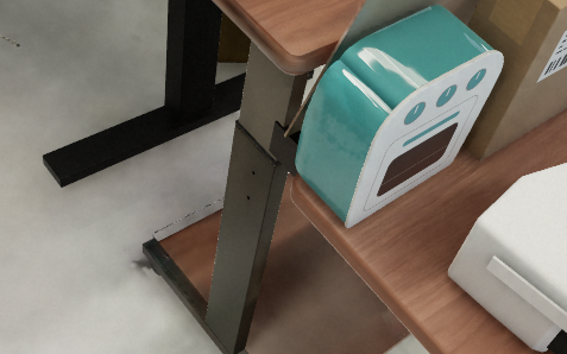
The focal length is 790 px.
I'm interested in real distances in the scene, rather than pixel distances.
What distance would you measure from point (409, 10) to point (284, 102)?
0.571 feet

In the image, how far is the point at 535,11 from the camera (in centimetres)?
72.1

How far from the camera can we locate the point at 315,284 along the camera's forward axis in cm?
138.7

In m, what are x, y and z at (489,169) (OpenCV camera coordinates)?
(0.228, -0.009, 0.861)

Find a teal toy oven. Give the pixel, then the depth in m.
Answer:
(404,69), 0.670 m

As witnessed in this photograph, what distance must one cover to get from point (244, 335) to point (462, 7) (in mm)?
650

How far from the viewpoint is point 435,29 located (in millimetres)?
710

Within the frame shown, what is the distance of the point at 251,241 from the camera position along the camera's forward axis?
3.388ft

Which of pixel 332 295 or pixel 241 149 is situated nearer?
pixel 241 149

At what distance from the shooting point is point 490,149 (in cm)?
85.6

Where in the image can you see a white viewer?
(555, 291)

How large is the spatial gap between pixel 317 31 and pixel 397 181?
16.5 centimetres

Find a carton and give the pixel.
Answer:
[528, 13]

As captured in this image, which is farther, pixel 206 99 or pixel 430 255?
pixel 206 99

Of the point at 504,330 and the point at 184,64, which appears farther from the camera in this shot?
the point at 184,64

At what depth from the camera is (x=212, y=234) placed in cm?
142.4

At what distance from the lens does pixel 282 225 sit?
1460mm

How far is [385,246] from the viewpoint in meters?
0.773

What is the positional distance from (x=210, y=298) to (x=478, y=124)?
0.570 metres

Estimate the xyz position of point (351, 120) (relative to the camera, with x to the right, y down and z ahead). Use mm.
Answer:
(59, -49, 683)
